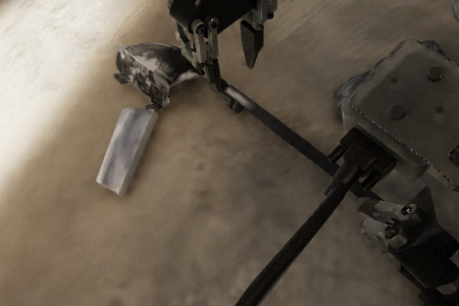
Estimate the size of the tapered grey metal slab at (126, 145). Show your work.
Actual span ~ 12.8 cm
Edge pixels: (108, 189), (142, 107)
Span in pixels = sqrt((142 - 108)**2 + (189 - 107)**2) = 89 px
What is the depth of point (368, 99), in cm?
14.1
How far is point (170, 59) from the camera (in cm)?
51.5
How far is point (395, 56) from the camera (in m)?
0.142
